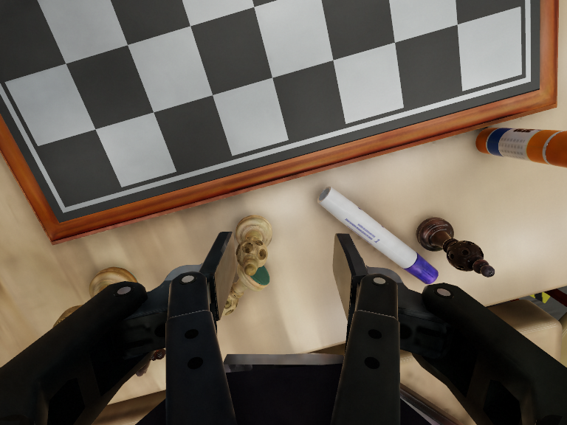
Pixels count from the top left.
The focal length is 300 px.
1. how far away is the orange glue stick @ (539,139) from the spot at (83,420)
Approx. 9.6 inches
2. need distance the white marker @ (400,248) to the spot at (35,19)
Approx. 11.0 inches
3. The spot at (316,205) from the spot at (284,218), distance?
Approx. 1.1 inches
